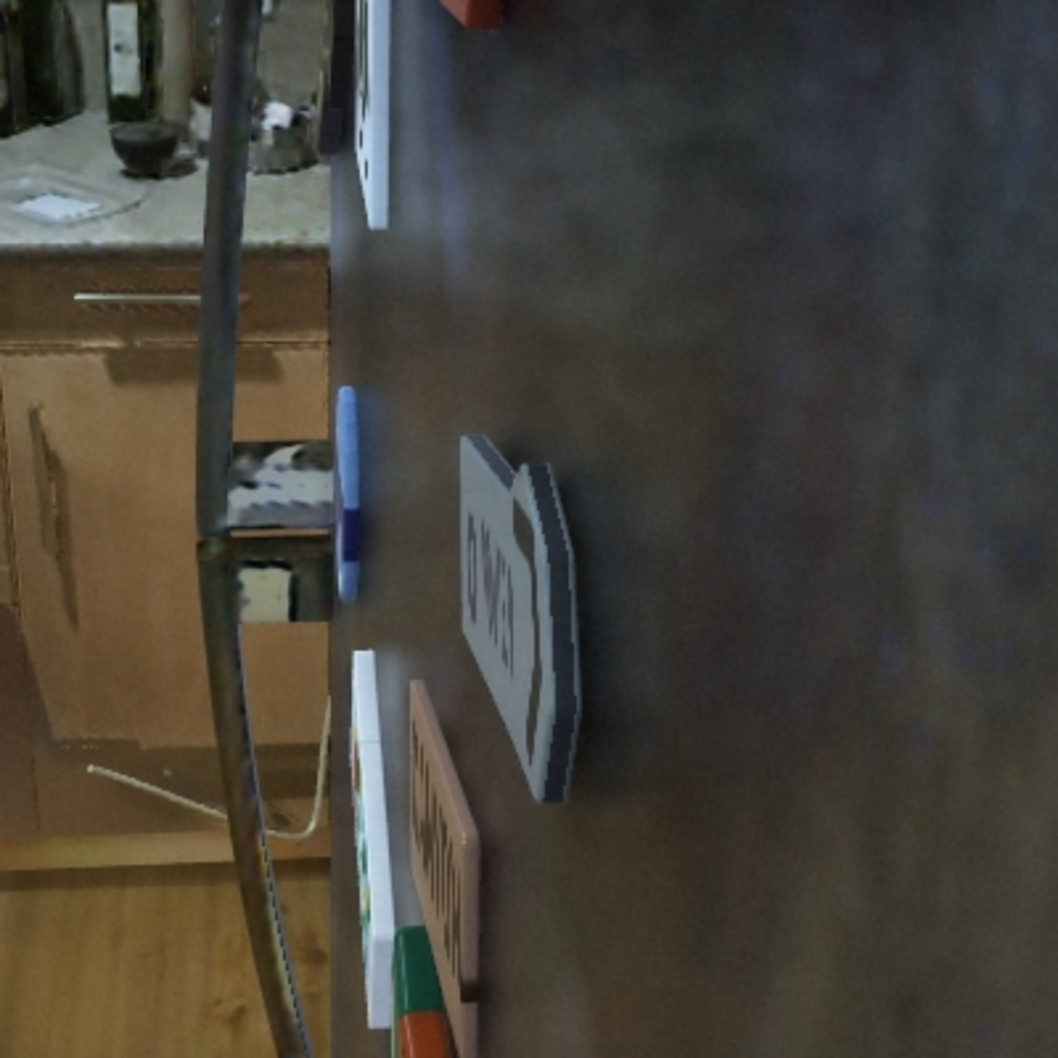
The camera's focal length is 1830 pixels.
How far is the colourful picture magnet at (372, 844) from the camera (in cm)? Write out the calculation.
True size ≈ 10.5 cm
Opposite edges: (360, 651), (385, 1028)
Size in the image = sqrt((385 - 360)^2 + (1028 - 651)^2) = 378 px
Distance = focal length * true size / size in the image = 1830 * 10.5 / 378 = 50.8 cm
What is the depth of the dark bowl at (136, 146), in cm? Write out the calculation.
True size ≈ 8.3 cm
Opposite edges: (111, 146), (179, 146)
Size in the image = 179 - 111 = 68 px
Distance = focal length * true size / size in the image = 1830 * 8.3 / 68 = 223.4 cm
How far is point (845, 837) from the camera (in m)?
0.123
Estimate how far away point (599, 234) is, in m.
0.198
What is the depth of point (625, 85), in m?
0.183
